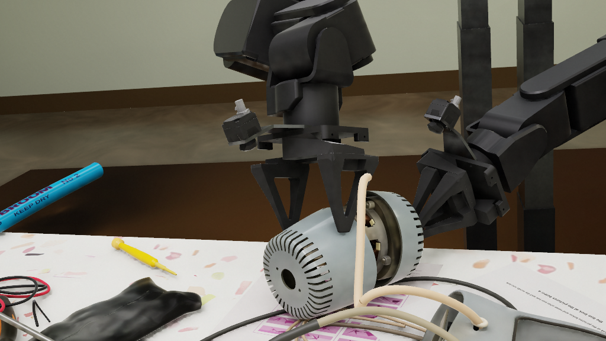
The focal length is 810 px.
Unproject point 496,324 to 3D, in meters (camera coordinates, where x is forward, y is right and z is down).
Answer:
(0.626, 0.151, 0.120)

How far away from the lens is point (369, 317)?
2.624ft

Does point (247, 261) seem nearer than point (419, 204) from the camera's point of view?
No

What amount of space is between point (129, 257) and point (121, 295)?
5.34 inches

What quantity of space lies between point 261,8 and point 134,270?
34.7 centimetres

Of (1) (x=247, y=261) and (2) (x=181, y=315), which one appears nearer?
(2) (x=181, y=315)

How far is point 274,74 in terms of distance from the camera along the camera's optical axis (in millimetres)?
823

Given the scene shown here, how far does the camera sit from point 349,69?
80.4 centimetres

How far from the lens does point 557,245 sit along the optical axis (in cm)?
247.3

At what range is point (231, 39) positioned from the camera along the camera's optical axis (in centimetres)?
102.0

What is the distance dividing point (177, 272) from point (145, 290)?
8.9 cm

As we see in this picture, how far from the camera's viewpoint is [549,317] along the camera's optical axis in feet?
2.513

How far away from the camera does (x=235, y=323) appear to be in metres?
0.816

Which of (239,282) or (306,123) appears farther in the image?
(239,282)

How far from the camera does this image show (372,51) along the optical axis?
2.767ft

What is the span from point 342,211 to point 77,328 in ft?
0.946

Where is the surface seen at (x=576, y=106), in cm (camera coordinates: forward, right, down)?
(94.7, 32.2, -7.5)

